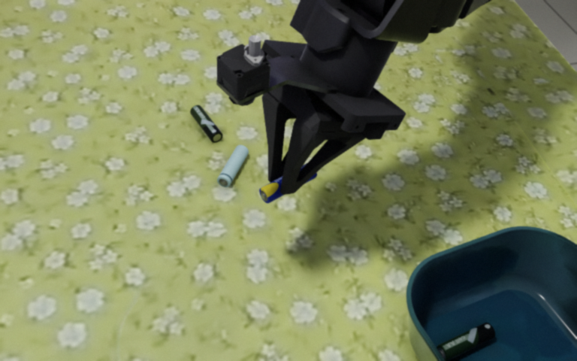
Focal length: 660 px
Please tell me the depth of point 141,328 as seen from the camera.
20.7 in
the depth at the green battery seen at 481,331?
20.7 in
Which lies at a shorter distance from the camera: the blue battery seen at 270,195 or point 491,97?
the blue battery seen at 270,195
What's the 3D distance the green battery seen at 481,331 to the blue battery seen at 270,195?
7.9 in
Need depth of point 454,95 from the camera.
29.9 in
